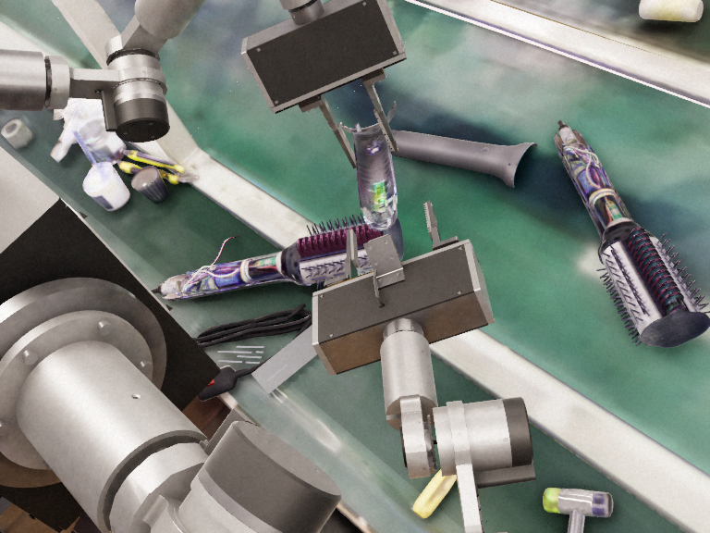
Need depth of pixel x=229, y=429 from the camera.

534mm

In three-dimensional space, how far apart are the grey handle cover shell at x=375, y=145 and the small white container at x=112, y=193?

531mm

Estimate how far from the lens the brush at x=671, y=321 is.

994mm

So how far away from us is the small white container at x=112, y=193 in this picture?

1518mm

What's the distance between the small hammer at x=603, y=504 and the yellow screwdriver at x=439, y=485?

173mm

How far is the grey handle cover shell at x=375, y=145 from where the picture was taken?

1174mm

